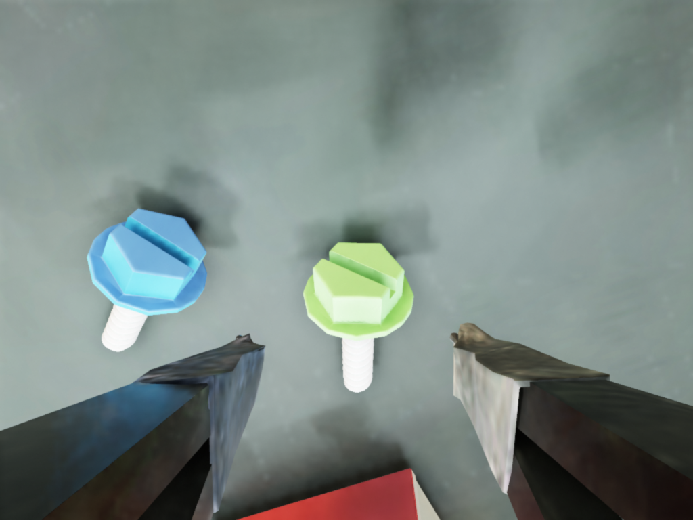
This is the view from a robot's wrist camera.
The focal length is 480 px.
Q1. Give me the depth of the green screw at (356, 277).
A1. 14cm from the camera.

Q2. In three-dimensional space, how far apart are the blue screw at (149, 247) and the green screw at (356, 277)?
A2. It's about 6cm.

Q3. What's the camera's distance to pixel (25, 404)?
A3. Approximately 20cm.

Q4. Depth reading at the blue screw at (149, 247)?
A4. It's about 14cm away.

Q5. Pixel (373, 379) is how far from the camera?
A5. Roughly 19cm.

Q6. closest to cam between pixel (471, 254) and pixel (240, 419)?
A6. Pixel (240, 419) is closer.

